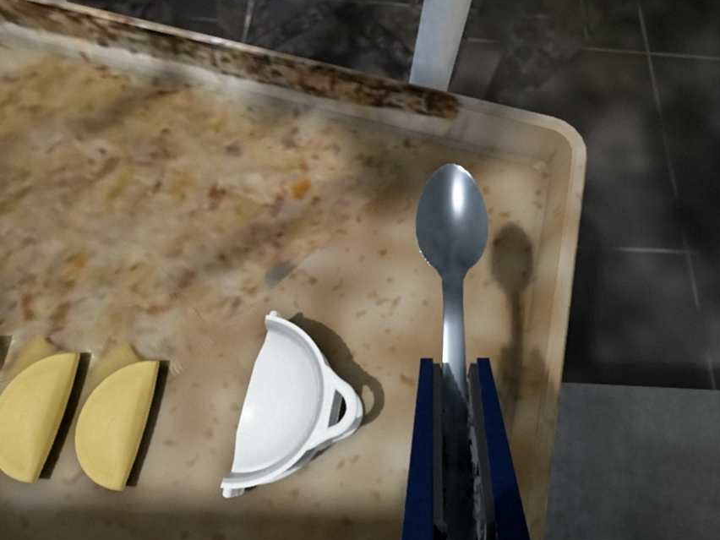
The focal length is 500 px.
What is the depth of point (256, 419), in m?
0.224
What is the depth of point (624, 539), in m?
0.303
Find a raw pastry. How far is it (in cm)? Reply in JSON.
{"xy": [29, 410], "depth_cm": 22.9}
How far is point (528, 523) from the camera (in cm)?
21.7
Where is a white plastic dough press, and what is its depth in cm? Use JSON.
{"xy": [300, 379], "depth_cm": 23.6}
